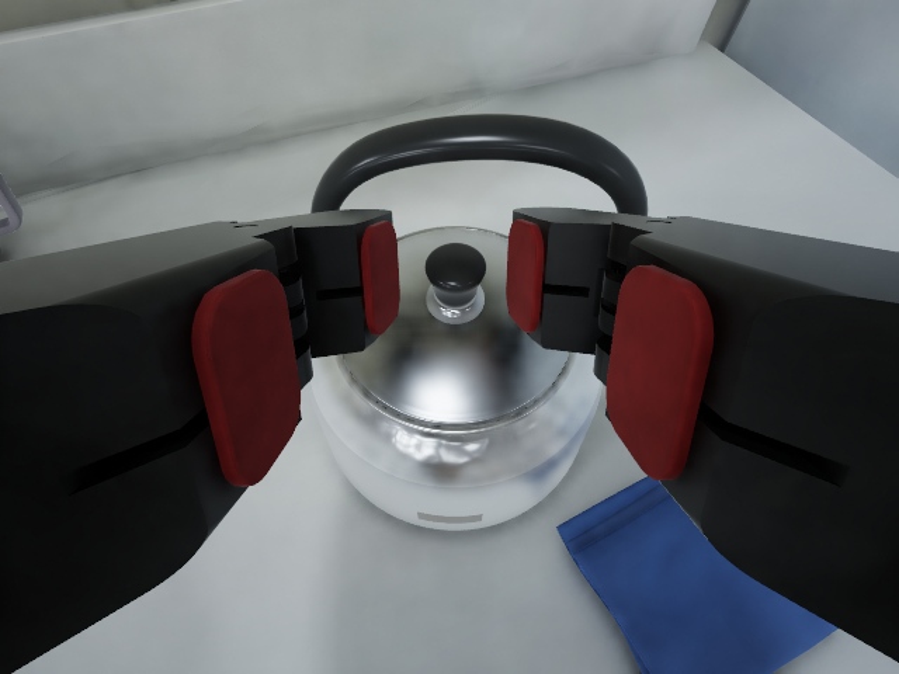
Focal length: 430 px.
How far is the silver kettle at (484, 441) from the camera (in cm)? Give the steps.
True size ≈ 11.5 cm
Opposite edges: (328, 442), (582, 441)
Size in pixels = √((582 - 328)² + (442 - 441)²) = 254 px
Distance = focal length · true size / size in pixels = 430 · 11.5 / 254 = 19.5 cm
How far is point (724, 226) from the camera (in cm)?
9.5
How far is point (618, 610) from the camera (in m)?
0.209
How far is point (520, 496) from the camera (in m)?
0.202
